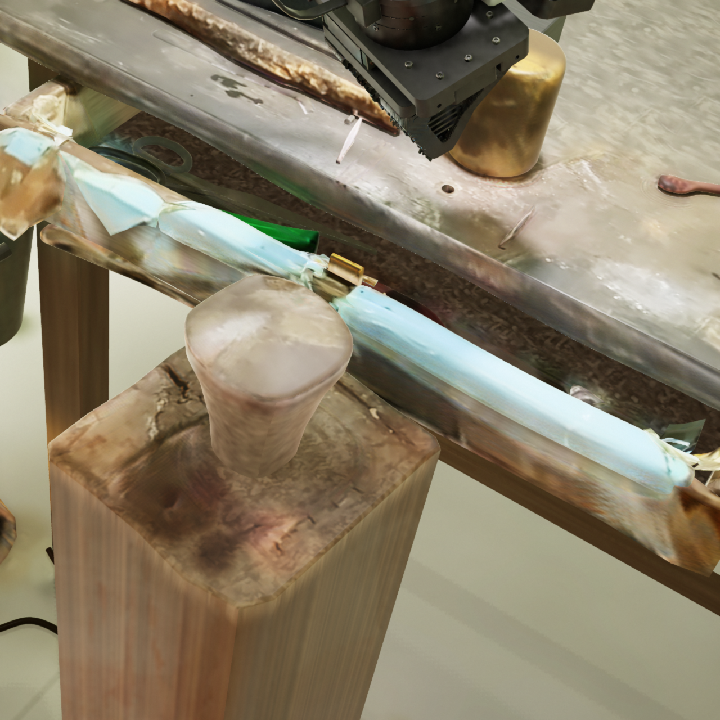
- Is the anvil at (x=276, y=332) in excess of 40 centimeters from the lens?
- Yes
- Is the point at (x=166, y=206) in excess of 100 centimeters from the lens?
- No
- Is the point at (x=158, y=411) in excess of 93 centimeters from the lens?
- No
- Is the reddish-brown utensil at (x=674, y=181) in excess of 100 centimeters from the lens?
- No
